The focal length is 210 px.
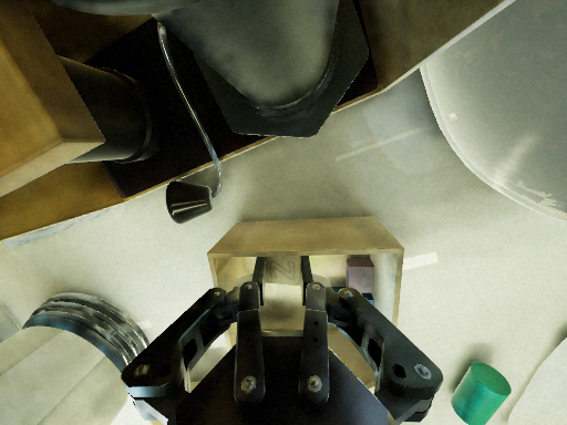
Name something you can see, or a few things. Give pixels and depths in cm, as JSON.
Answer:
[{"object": "green block", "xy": [474, 394], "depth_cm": 20.5}, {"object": "paper towel holder", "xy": [115, 354], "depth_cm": 24.9}, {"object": "pinkish brown block", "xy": [359, 268], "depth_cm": 18.5}]

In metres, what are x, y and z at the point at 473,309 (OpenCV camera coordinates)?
(0.185, 0.094, 0.205)

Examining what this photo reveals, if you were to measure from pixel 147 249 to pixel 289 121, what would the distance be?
8.07 inches

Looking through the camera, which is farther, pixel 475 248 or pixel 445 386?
pixel 445 386

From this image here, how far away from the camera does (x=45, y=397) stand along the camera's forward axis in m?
0.184

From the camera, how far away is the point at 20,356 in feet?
0.643

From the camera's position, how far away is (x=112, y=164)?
0.188m

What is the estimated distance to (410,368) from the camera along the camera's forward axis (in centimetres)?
9.0

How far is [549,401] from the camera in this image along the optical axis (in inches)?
8.86

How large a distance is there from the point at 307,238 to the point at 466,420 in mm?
264

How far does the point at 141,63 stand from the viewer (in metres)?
0.160

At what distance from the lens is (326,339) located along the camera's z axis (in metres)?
0.098

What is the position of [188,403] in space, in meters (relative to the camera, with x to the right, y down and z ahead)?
(-0.036, 0.073, 0.081)

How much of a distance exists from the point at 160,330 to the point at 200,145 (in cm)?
24.1

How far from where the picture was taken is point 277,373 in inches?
3.55

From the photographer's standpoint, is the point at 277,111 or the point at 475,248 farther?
the point at 475,248

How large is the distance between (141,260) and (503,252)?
35.7cm

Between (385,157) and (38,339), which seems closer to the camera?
(385,157)
